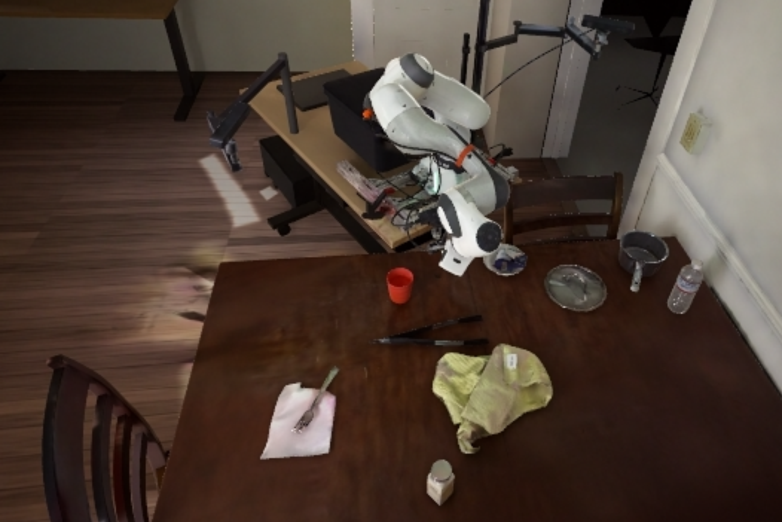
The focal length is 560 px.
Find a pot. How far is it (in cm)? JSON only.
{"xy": [647, 249], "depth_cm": 187.2}
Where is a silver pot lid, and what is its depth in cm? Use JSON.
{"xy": [570, 278], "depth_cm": 174.8}
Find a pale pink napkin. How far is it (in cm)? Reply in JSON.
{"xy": [308, 439], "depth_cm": 129.4}
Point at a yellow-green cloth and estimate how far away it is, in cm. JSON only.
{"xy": [489, 406], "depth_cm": 134.1}
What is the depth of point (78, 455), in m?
1.107
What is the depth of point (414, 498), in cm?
121.2
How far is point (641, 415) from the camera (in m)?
1.413
